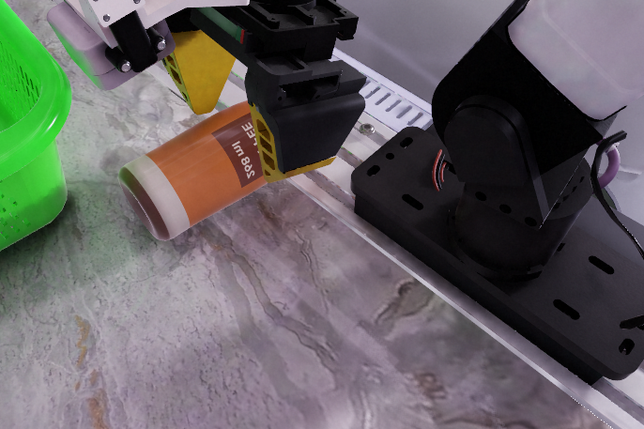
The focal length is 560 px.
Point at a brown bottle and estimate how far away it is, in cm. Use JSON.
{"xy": [188, 190], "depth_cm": 33.9}
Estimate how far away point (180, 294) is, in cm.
35.3
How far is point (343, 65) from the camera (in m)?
0.293
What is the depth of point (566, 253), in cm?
33.6
